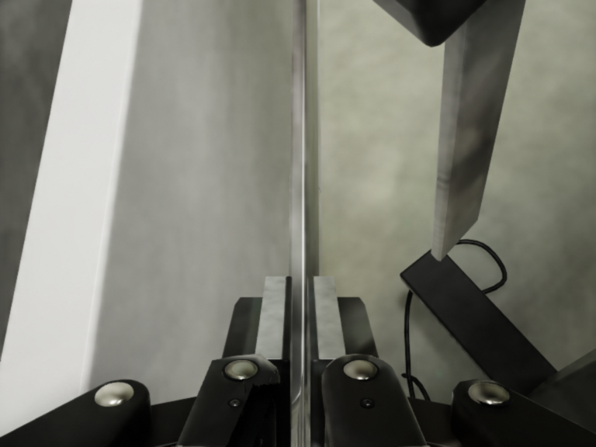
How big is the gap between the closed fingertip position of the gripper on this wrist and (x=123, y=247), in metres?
0.05

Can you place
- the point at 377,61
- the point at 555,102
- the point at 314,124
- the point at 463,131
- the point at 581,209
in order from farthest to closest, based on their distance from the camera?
the point at 377,61 > the point at 555,102 > the point at 581,209 > the point at 314,124 > the point at 463,131

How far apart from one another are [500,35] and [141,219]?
3.04 inches

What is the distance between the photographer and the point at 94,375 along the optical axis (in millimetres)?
94

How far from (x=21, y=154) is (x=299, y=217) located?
0.24 meters

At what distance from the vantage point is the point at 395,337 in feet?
3.08

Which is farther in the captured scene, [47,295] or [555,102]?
[555,102]

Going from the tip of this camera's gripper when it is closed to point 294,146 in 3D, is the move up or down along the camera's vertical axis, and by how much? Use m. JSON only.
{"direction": "up", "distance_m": 0.043}

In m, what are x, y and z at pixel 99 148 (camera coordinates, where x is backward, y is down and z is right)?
(-0.108, -0.015, -0.039)

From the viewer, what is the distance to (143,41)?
0.12 m

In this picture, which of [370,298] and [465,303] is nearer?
[465,303]

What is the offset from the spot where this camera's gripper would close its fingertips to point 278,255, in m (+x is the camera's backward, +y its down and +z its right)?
(-0.091, -0.009, -0.008)

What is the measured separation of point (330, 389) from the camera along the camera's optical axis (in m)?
0.08

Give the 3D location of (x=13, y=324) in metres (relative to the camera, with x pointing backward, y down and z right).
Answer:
(-0.098, 0.018, -0.051)

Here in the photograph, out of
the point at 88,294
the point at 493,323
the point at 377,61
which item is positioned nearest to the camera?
the point at 88,294

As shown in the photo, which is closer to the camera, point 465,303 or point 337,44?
point 465,303

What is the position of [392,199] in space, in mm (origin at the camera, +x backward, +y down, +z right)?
(-1030, -44, 176)

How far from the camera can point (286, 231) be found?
0.24 meters

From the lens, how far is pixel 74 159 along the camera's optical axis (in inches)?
4.28

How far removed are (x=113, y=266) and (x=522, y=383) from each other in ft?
2.63

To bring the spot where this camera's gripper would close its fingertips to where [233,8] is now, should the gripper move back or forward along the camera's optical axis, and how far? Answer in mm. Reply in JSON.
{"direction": "forward", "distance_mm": 56}

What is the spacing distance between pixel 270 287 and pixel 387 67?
1.09 m

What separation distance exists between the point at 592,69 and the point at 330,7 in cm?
55.1

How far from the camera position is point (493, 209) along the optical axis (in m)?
0.98

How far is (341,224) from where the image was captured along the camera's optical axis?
3.397ft

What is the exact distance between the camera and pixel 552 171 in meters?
0.98

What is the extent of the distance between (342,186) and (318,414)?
976mm
